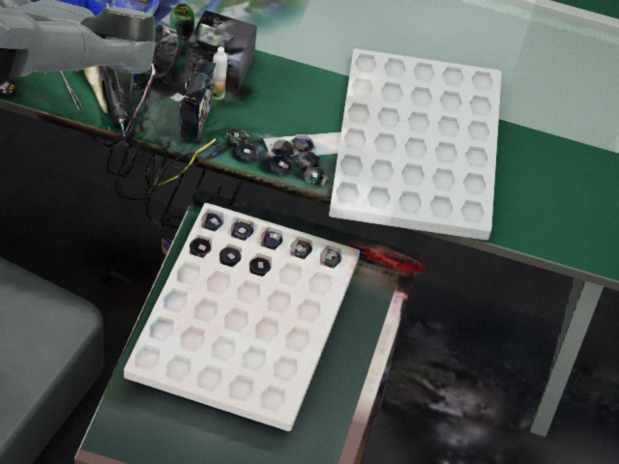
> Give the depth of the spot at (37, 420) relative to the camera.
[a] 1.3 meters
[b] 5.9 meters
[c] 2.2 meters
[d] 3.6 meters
d
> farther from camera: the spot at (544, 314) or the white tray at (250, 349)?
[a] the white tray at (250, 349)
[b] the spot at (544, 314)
b
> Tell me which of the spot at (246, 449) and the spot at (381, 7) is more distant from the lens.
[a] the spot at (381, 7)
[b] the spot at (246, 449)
a
